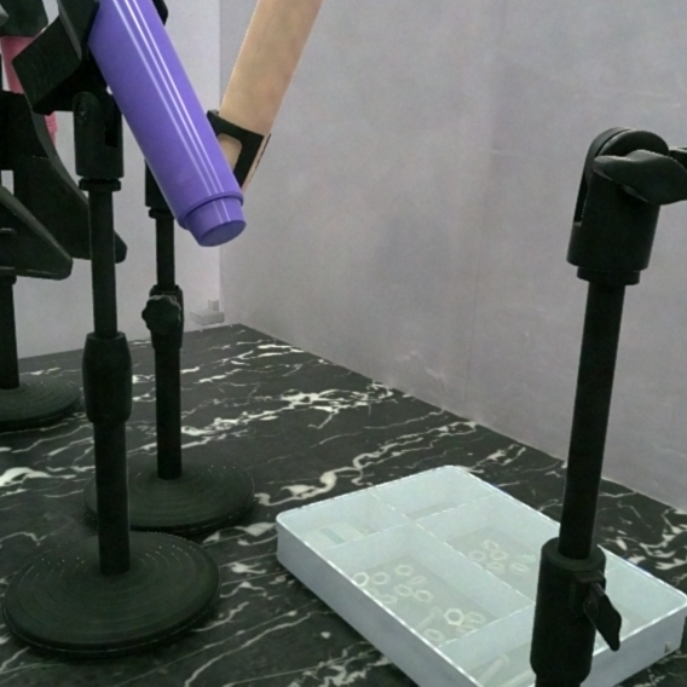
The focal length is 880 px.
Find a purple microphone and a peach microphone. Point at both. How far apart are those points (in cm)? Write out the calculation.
Purple microphone: pixel (127, 17), depth: about 37.2 cm
Peach microphone: pixel (282, 38), depth: about 49.6 cm
Gap across the image: about 5.6 cm
Depth gap = 49.6 - 37.2 = 12.4 cm
Total distance = sqrt(gap across the image^2 + depth gap^2) = sqrt(5.6^2 + 12.4^2) = 13.6 cm
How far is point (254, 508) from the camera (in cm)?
59.5
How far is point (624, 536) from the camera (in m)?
0.59
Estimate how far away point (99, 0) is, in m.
0.37
